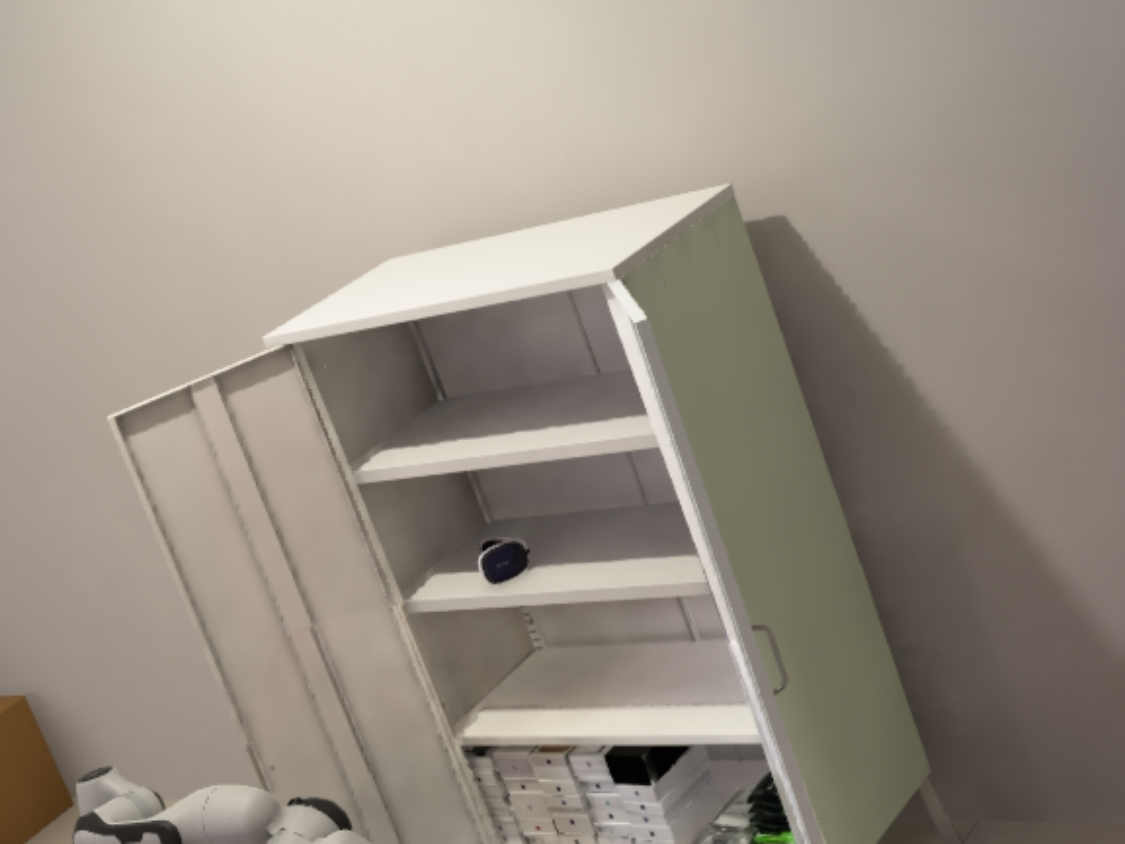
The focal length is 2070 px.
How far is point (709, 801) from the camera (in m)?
3.893
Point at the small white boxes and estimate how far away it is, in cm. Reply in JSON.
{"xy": [696, 755], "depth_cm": 385.2}
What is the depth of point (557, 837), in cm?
398.6
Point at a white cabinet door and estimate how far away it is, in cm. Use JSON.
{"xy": [321, 649], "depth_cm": 390.9}
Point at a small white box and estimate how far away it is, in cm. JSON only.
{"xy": [643, 833], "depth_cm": 383.3}
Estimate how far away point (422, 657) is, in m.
3.955
